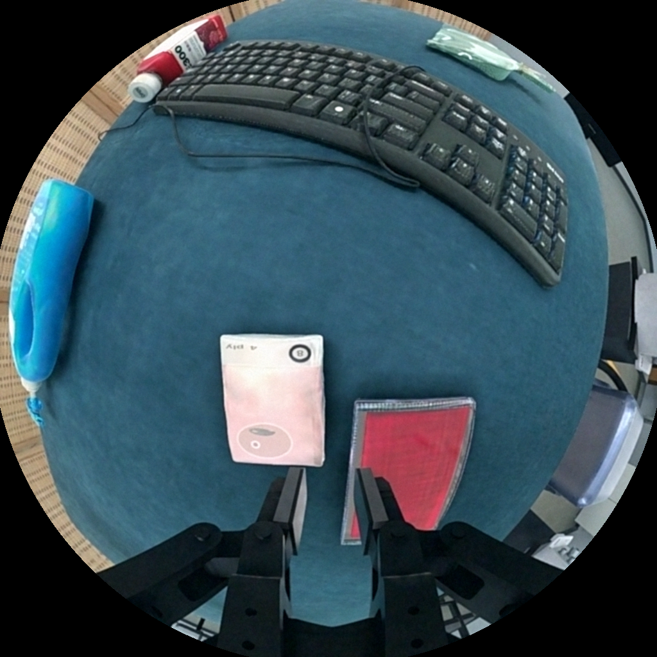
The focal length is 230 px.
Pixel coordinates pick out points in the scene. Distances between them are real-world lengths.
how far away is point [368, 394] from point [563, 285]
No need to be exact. about 8 inches
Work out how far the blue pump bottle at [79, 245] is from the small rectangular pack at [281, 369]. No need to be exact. about 9 inches
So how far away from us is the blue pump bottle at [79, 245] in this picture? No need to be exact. about 5 inches
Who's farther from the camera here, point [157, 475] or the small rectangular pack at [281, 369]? point [157, 475]
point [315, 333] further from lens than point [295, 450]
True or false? true
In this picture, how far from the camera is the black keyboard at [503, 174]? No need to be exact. about 5 inches
